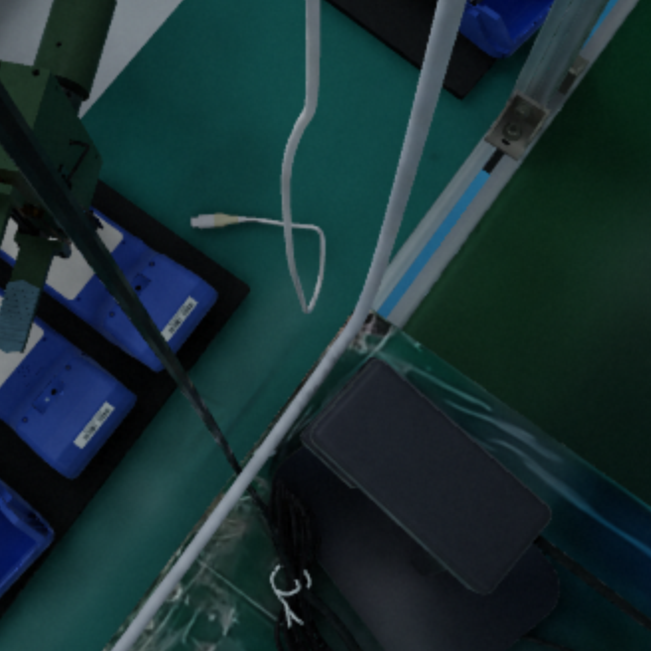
Need depth of point 455,128 from the camera. [cm] Round it. Number only.
83
Is the white usb cable at 312,0 out past 10cm from the camera?
Yes.
I need to know if point 40,276 is closer than 100cm to the camera.
Yes.
How far does the black barcode scanner at 411,467 lie from the point of view of this shot, in cm? Round it. Number only.
44
How far is point 167,608 from me, looking through this camera, in cm? Round it. Number only.
64
which is deeper point 165,624 or point 517,407
point 517,407
